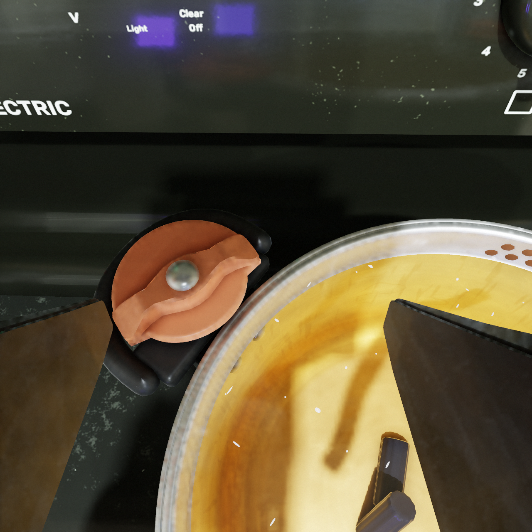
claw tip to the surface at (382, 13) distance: 0.13 m
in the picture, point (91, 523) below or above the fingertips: below
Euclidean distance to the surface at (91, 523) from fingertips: 0.25 m
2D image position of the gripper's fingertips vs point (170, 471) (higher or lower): higher
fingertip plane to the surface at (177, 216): 0.08 m
